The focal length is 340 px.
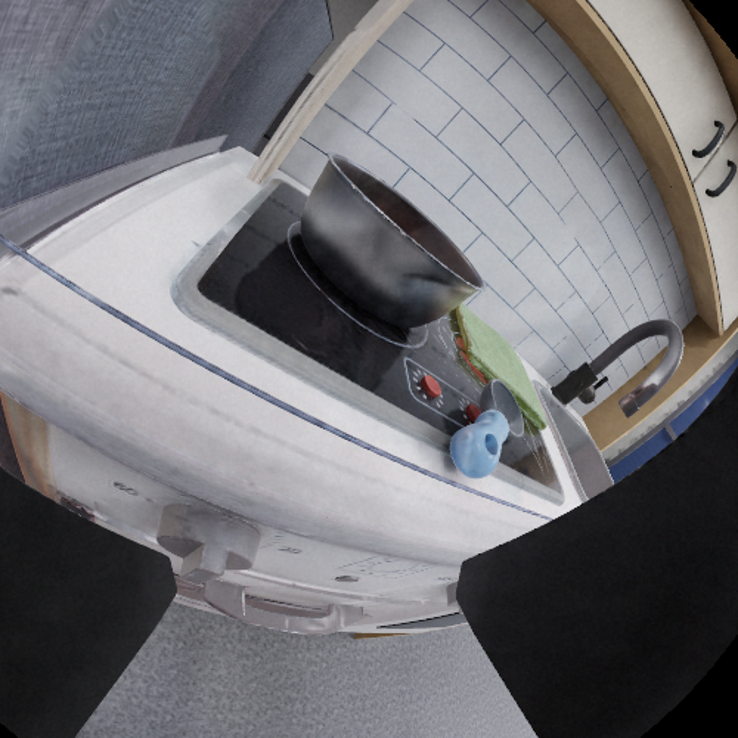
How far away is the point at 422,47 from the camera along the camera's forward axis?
19.6cm

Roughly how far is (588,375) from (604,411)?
0.155 meters

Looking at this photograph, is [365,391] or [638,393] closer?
[365,391]

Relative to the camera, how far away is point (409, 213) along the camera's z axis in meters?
0.232

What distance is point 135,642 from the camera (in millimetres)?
41

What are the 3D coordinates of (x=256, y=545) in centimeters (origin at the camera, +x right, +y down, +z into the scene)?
(-4.1, 6.8, 11.5)

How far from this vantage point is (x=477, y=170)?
274 mm

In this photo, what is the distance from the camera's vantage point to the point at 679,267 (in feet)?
1.115

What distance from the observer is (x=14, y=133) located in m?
0.070

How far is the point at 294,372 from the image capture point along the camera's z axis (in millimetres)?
116

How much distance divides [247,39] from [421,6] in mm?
197

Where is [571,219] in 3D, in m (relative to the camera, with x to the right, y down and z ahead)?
(0.225, -0.155, 0.305)

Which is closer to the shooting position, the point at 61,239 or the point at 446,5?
the point at 61,239

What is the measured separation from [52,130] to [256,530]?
23.5 centimetres

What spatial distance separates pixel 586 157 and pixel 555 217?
0.077 m

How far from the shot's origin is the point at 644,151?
0.234 meters

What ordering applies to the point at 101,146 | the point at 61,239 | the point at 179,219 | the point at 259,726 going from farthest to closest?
the point at 259,726
the point at 101,146
the point at 179,219
the point at 61,239
